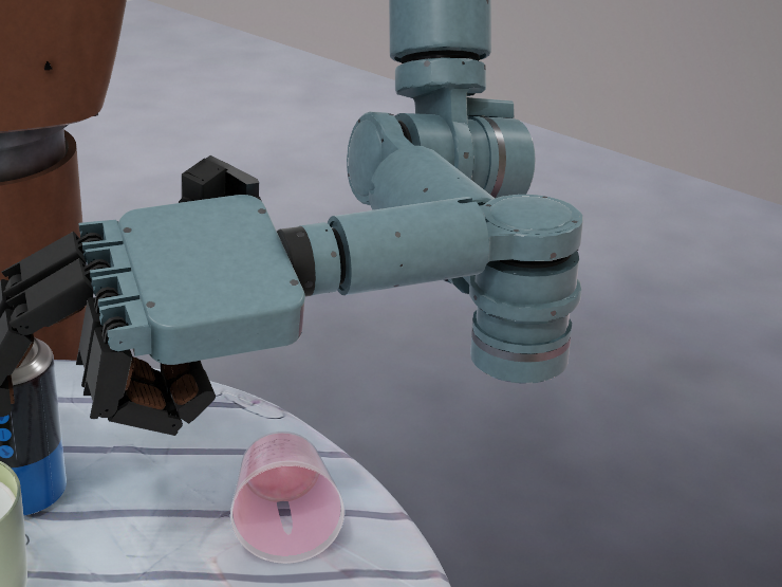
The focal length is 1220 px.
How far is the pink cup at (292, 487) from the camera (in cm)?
81.7
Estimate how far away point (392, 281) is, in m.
0.723
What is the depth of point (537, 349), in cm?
76.2
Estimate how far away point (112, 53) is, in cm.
99.6
